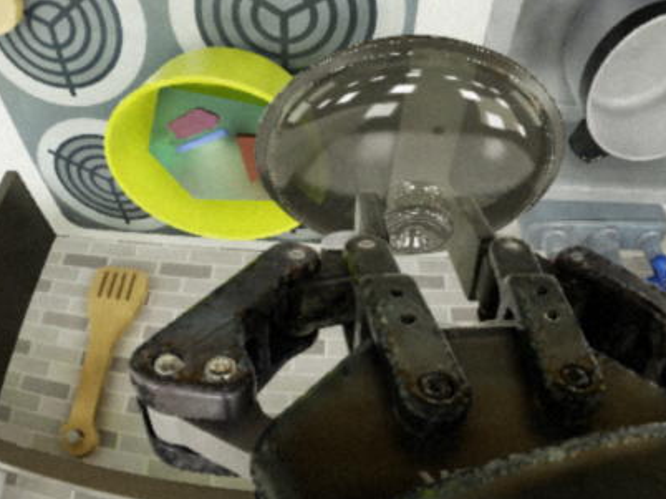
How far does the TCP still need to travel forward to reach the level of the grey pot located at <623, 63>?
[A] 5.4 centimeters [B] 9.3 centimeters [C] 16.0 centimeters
C

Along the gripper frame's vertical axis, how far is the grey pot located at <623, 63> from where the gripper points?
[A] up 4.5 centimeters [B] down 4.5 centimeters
A

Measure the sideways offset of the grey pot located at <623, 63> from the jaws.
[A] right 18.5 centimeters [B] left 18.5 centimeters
A

